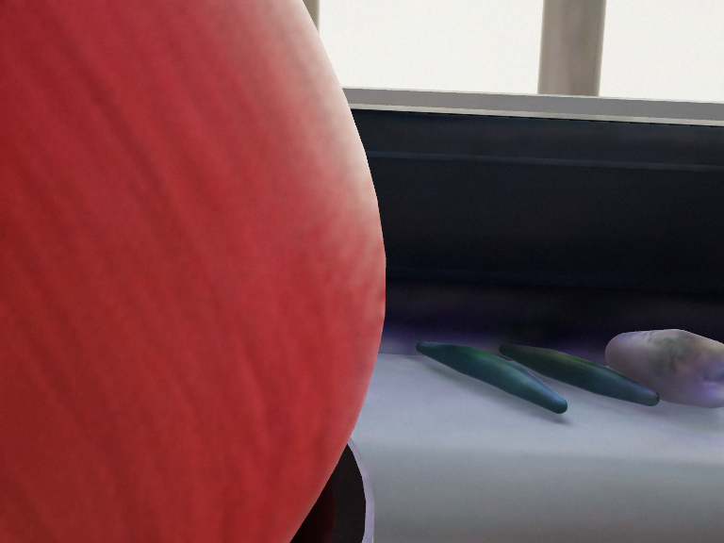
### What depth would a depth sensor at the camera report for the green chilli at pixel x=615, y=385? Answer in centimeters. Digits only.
36.0

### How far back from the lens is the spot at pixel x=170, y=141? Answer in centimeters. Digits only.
15.7

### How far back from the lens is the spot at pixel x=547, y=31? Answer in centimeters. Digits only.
50.2

